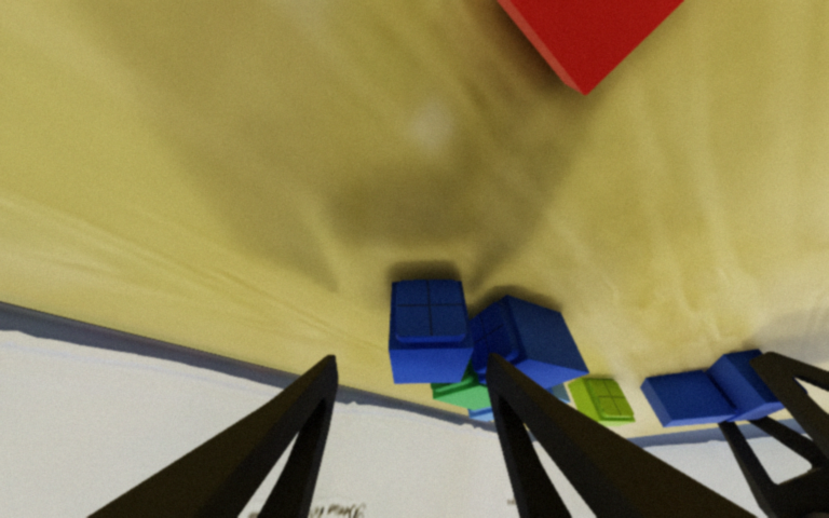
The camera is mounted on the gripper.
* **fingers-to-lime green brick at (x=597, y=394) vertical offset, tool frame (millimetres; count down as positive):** 97
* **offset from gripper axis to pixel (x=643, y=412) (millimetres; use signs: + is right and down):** (291, 218)
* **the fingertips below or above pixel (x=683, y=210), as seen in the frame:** below
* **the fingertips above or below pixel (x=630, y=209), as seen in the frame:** below
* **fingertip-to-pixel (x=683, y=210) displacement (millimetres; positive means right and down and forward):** (95, -61, 7)
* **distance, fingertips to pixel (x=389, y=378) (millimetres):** 120
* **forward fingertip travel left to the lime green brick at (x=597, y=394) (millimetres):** 65
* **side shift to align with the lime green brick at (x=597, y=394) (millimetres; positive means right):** 149
